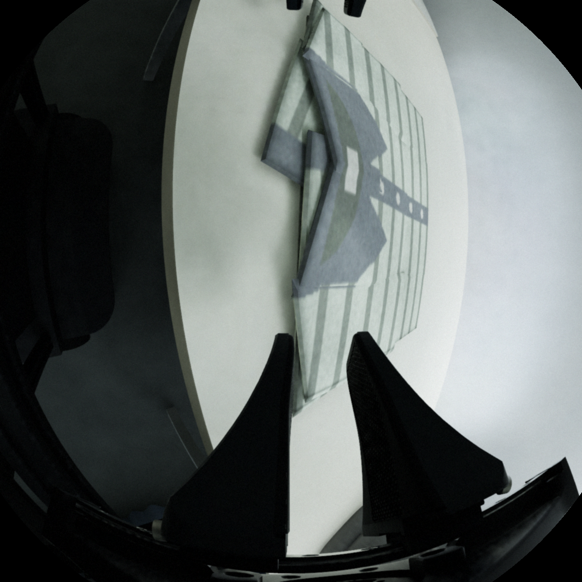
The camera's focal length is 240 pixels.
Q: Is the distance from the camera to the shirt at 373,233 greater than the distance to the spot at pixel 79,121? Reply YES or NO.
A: NO
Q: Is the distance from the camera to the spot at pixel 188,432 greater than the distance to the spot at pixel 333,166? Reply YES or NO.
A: YES
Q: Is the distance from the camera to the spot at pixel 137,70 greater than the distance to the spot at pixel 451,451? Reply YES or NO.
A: YES
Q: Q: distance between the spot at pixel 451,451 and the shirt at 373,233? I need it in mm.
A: 141
